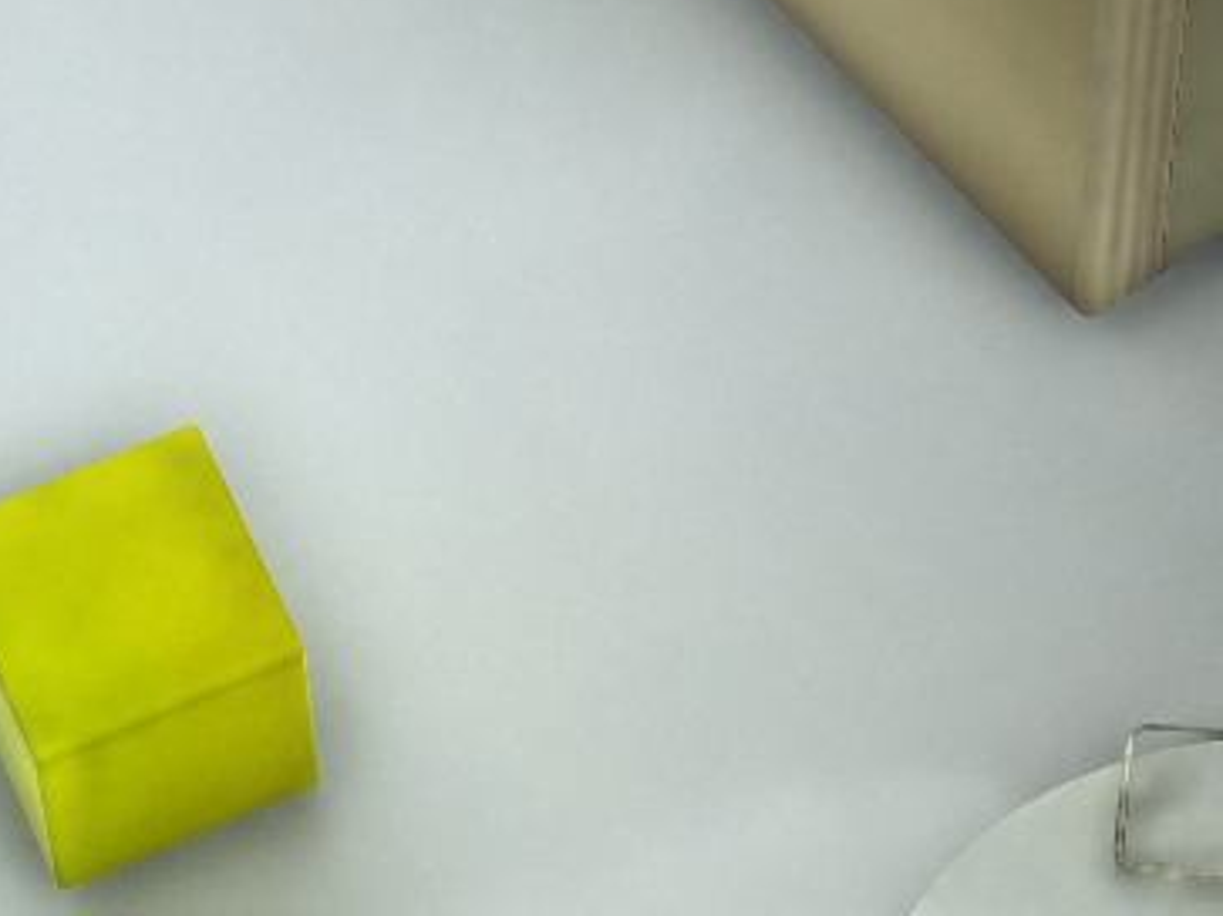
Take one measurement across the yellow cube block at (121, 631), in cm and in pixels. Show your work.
True size ≈ 4.0 cm
Edges: (57, 478), (205, 831)
Size in pixels = √((205 - 57)² + (831 - 478)²) = 383 px
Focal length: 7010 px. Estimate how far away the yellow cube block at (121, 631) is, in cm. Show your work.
Distance = focal length × true size / size in pixels = 7010 × 4.0 / 383 = 73.2 cm
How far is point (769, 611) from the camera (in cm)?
73.5
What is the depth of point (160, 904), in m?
0.719
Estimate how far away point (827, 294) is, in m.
0.755
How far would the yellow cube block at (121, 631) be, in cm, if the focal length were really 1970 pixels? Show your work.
Distance = focal length × true size / size in pixels = 1970 × 4.0 / 383 = 20.6 cm
